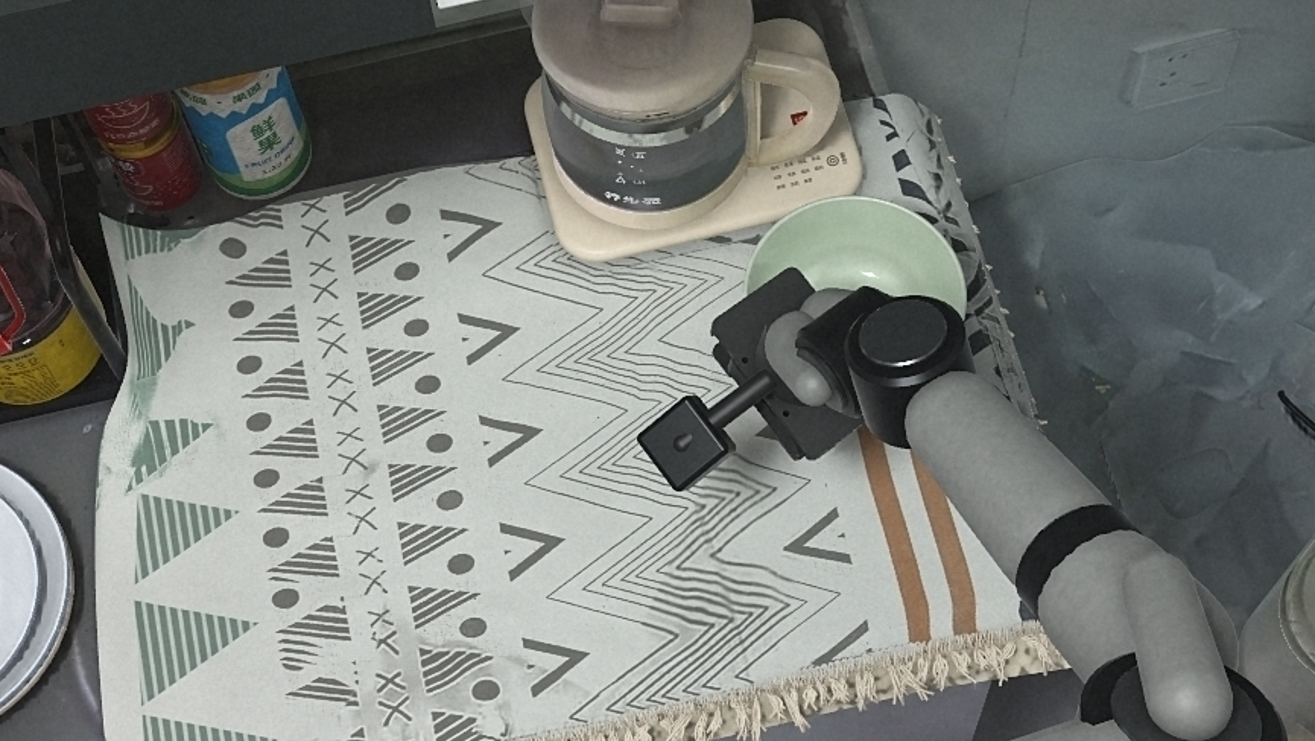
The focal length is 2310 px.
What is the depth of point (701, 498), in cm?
154.8
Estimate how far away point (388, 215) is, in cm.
165.4
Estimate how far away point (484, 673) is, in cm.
149.9
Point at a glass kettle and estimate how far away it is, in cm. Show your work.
Pixel: (654, 181)
Endpoints: (553, 156), (834, 117)
Size in the image = √((834 - 553)² + (156 - 117)²) = 284 px
Actual size ≈ 19.4 cm
Depth = focal length × actual size / size in the image = 2310 × 19.4 / 284 = 157.8 cm
